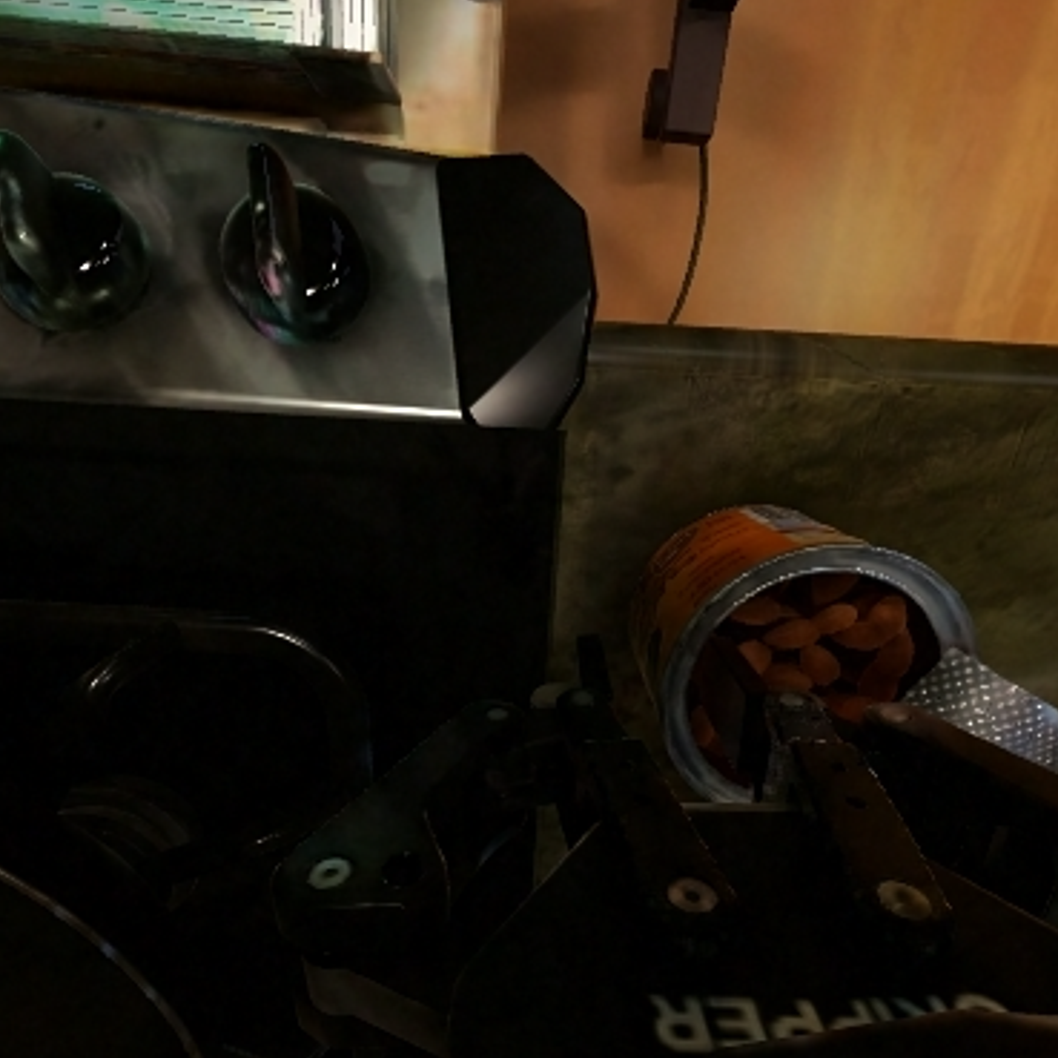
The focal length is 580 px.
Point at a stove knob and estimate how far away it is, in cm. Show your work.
Location: (302, 285)
Edges: (232, 302), (333, 200)
Apparent size = √((333 - 232)² + (302 - 200)²) = 144 px
True size ≈ 4.6 cm
Distance = focal length · true size / apparent size = 580 · 4.6 / 144 = 18.5 cm
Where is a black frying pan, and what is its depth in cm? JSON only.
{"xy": [24, 956], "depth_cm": 18.5}
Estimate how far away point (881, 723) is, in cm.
11.6
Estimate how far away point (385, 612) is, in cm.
20.7
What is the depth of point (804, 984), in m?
0.067
